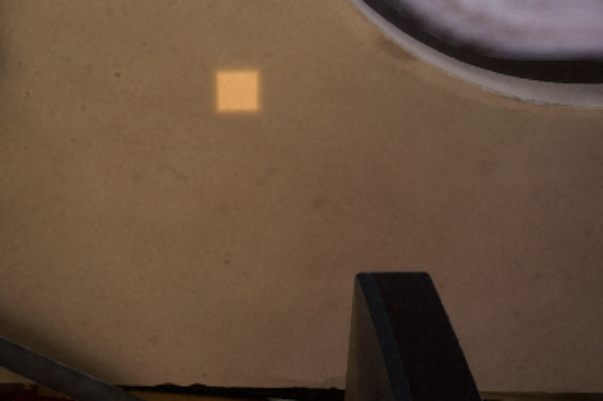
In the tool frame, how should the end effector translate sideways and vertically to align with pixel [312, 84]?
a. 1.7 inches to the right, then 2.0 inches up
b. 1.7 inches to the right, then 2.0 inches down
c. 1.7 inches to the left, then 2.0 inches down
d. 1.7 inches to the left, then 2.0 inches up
b. 1.7 inches to the right, then 2.0 inches down
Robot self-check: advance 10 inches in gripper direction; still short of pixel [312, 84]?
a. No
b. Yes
a. No
